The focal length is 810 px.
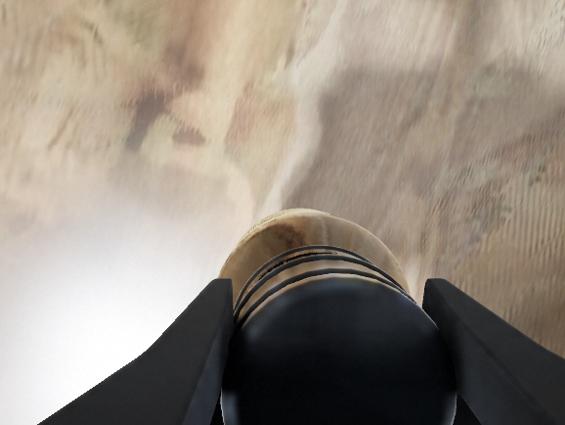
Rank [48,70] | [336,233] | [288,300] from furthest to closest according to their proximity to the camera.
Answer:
[48,70]
[336,233]
[288,300]

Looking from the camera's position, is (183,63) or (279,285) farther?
(183,63)

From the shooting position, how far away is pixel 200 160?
0.355 m

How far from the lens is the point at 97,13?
1.156 ft

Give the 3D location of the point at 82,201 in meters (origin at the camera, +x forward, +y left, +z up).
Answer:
(0.353, 0.087, 0.005)

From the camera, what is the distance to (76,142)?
0.353 metres

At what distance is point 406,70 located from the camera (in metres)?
0.357

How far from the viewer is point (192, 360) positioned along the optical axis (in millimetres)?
88

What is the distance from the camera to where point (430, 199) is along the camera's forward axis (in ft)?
1.176

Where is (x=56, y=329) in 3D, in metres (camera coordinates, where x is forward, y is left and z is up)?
(0.353, 0.099, -0.051)

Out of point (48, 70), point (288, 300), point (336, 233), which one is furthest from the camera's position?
point (48, 70)

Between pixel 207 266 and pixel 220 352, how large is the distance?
254mm

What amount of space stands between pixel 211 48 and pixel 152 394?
0.290m

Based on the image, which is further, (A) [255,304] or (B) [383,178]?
(B) [383,178]

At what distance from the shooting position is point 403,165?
14.09 inches

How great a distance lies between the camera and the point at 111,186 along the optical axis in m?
0.353

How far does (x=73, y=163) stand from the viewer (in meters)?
0.353

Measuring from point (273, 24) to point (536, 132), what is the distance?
0.124 meters

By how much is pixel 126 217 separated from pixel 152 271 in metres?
0.026

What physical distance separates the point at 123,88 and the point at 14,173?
0.197ft

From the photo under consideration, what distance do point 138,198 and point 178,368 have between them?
0.899 ft

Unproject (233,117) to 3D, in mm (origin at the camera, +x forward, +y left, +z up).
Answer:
(355, 21, 41)

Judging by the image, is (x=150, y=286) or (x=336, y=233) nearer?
(x=336, y=233)
